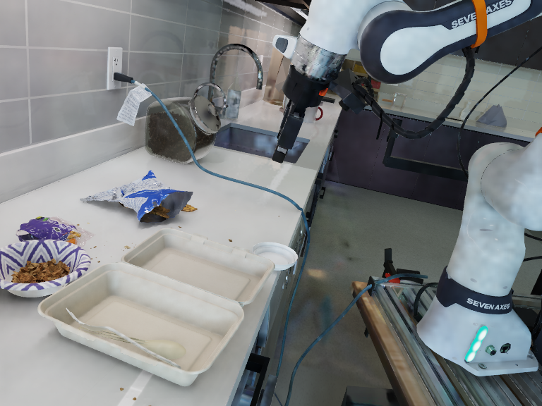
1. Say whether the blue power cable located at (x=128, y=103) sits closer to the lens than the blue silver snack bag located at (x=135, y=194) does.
no
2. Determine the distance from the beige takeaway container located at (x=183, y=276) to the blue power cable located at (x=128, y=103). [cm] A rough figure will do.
roughly 68 cm
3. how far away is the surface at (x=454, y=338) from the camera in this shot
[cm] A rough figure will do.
roughly 76 cm
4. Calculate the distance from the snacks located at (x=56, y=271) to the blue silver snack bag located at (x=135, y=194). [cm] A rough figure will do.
roughly 30 cm
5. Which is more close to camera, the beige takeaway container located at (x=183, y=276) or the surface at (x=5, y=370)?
the surface at (x=5, y=370)
